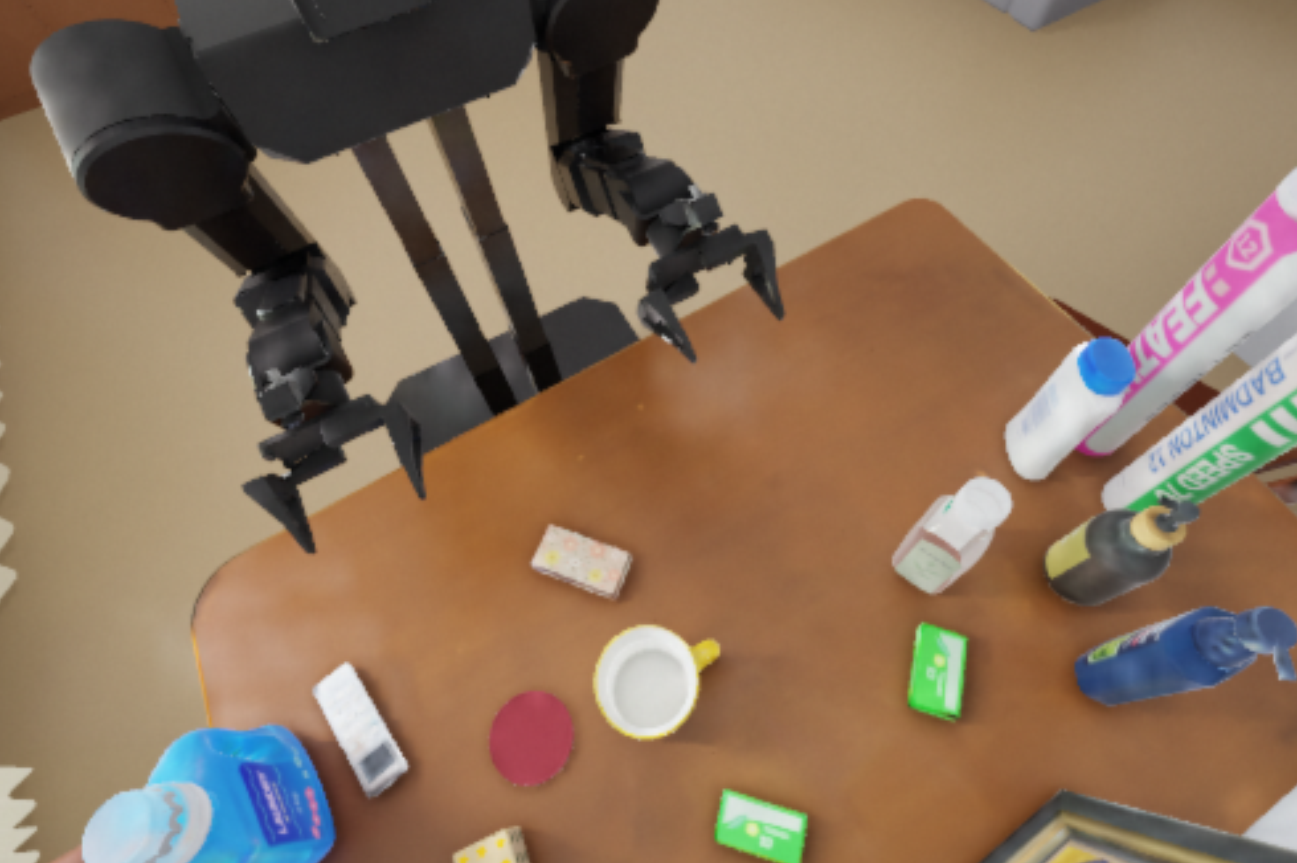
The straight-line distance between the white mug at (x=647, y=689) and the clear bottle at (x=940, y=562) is 33.5 centimetres.
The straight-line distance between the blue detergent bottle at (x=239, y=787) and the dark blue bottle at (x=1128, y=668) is 80.5 centimetres.
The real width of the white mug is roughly 10.2 centimetres.
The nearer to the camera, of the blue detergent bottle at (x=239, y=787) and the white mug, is the blue detergent bottle.
